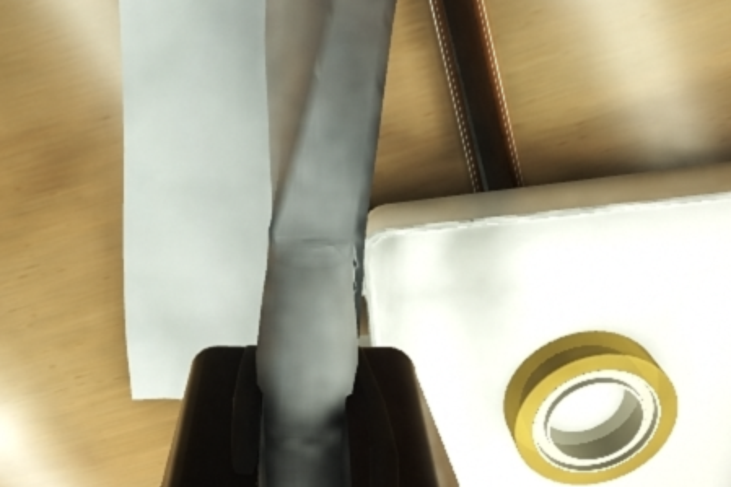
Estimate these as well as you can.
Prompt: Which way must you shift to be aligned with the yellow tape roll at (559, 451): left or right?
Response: right

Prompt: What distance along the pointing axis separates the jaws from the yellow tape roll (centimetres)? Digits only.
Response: 11.1

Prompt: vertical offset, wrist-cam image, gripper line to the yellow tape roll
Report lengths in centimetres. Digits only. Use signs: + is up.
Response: -9.2

